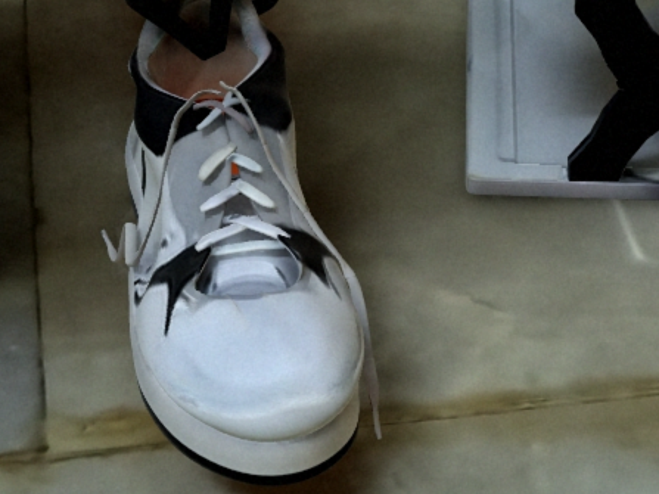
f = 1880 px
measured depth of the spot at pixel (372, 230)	110 cm
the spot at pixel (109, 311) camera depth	104 cm
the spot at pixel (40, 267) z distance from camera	107 cm
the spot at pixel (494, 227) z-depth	110 cm
